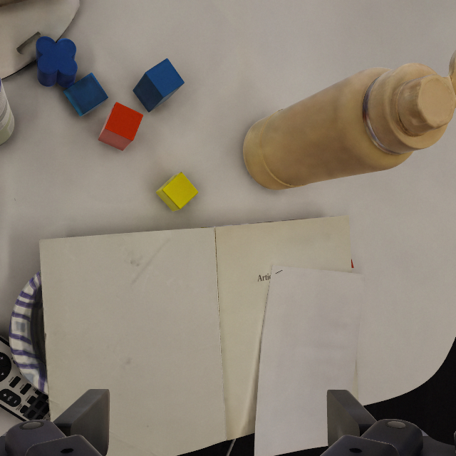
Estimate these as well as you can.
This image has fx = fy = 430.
Would a 0.1 meters advance of the TCP along its approach vector fall short of the small blue block @ column 83, row 94?
Yes.
Shift needed to aim at the blue flower-shaped block @ column 50, row 60, excluding any forward motion? A rough figure will do. Answer in a sentence.
Translate 0.17 meters left and 0.25 meters up.
Lining up with the beige water bottle @ column 293, row 140 — what's the left/right and up/down move for the gripper? A rough figure will do. Answer in a sentence.
The move is 0.07 meters right and 0.18 meters up.
Which way is the small blue block @ column 83, row 94, left or right of the gripper jaws? Answer in a sentence.
I'm going with left.
0.3 meters forward along the gripper axis — would that still leave it short of the beige water bottle @ column 293, row 140?
No.
